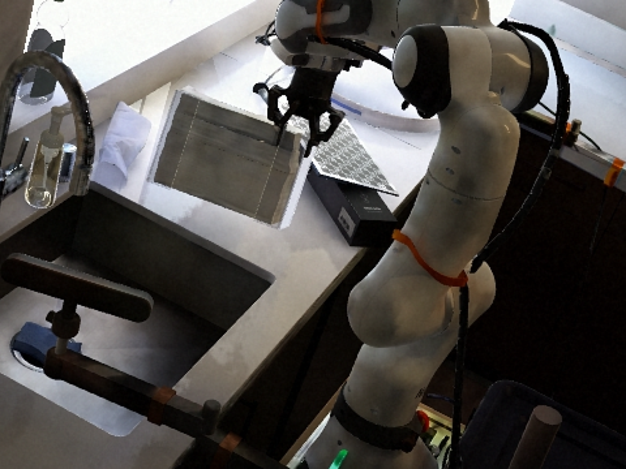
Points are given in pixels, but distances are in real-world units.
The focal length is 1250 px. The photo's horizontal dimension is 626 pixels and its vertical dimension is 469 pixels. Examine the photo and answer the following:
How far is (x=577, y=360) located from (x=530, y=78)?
2.000 m

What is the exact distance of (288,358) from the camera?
7.904ft

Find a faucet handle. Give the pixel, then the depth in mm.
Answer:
(14, 170), 2143 mm

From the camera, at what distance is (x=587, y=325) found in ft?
11.351

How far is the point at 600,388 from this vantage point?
11.557ft

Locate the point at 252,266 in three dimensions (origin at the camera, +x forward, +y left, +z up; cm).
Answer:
(229.0, 11.1, -5.9)

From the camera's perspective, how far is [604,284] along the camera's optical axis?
3392mm

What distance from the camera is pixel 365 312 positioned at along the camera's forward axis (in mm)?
1659

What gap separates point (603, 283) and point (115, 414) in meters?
1.723

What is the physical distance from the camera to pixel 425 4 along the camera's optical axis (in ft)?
5.568

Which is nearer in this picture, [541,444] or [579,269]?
[541,444]

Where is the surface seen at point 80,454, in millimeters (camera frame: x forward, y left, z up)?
(1756, 327, -309)

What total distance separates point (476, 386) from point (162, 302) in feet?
5.121

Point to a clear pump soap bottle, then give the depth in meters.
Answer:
[44, 164], 2.188 meters

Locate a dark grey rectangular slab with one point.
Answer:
(206,130)

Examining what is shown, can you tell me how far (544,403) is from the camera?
77.12 inches

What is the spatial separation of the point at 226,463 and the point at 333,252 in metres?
1.017

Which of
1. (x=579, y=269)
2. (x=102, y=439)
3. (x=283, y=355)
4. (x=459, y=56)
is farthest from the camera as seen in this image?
(x=579, y=269)

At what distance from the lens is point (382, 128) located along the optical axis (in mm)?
2928
